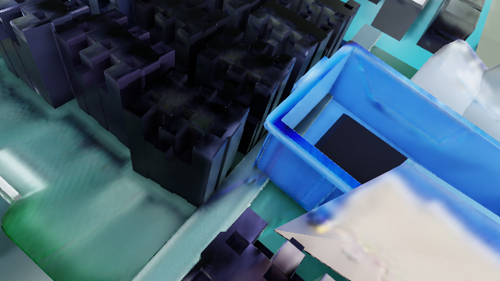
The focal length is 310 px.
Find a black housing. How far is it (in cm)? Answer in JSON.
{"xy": [176, 149], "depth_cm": 32.5}
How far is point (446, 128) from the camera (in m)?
0.461
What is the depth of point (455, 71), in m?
0.561
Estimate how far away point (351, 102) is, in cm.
54.2
